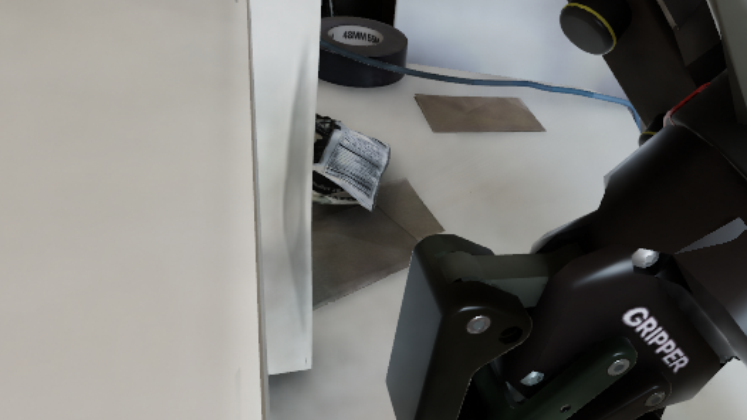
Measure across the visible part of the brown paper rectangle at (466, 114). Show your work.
Real size ≈ 16.7 cm
Edge pixels: (421, 113), (535, 116)
Apparent size = √((535 − 421)² + (116 − 113)²) = 114 px
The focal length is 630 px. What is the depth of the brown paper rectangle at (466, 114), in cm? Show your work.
Distance = focal length × real size / apparent size = 630 × 16.7 / 114 = 92.3 cm
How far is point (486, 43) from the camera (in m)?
1.542
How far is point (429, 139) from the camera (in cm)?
81.2
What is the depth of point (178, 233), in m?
0.122
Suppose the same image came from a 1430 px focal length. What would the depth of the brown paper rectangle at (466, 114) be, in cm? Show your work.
Distance = focal length × real size / apparent size = 1430 × 16.7 / 114 = 209.5 cm
